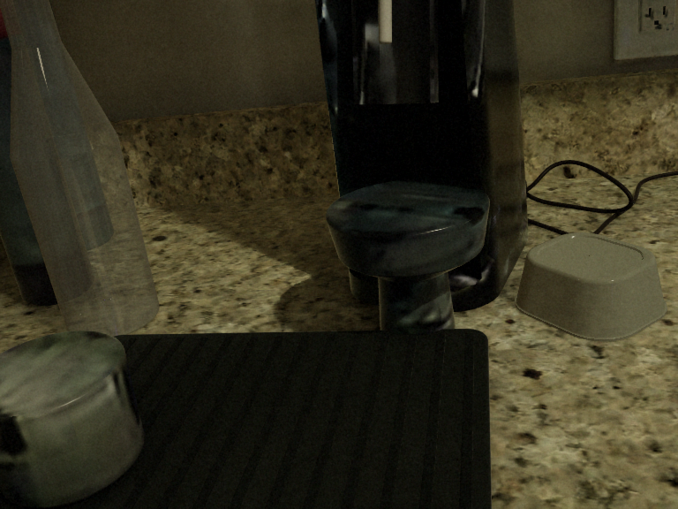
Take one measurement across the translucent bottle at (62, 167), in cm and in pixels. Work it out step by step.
Physical size ~ 7.5 cm
Edges: (16, 179), (121, 152)
Apparent size = sqrt((121 - 16)**2 + (179 - 152)**2) = 108 px
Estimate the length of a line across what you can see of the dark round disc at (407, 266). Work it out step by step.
Physical size ~ 11.1 cm
Edges: (407, 179), (407, 334)
Apparent size = 334 - 179 = 155 px
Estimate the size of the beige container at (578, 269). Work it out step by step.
Physical size ~ 9.9 cm
Edges: (523, 268), (667, 307)
Apparent size = sqrt((667 - 523)**2 + (307 - 268)**2) = 149 px
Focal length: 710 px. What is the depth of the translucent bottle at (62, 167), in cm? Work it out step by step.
Distance from the camera = focal length * physical size / apparent size = 710 * 7.5 / 108 = 49.3 cm
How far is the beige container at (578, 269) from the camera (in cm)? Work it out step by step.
Distance from the camera = focal length * physical size / apparent size = 710 * 9.9 / 149 = 47.2 cm
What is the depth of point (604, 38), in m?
0.708
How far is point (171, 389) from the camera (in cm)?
45.6
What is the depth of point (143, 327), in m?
0.565
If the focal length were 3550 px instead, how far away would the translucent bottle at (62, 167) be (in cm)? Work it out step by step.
Distance from the camera = focal length * physical size / apparent size = 3550 * 7.5 / 108 = 246.5 cm
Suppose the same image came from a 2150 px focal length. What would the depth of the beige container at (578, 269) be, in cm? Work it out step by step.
Distance from the camera = focal length * physical size / apparent size = 2150 * 9.9 / 149 = 142.9 cm
